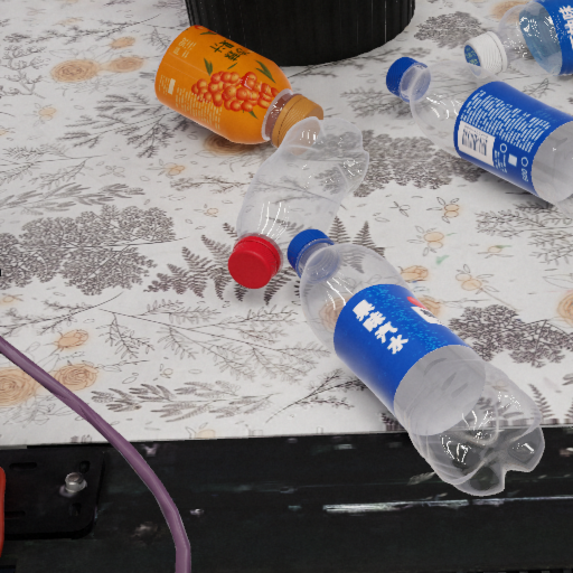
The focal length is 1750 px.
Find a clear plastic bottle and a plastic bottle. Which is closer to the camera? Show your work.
Clear plastic bottle: pixel (272, 210), depth: about 110.4 cm
Plastic bottle: pixel (231, 74), depth: about 123.8 cm
Comparison: 110.4 < 123.8
Answer: clear plastic bottle
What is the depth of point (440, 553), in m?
0.902
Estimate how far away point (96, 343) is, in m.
1.090
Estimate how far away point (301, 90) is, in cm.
133.8
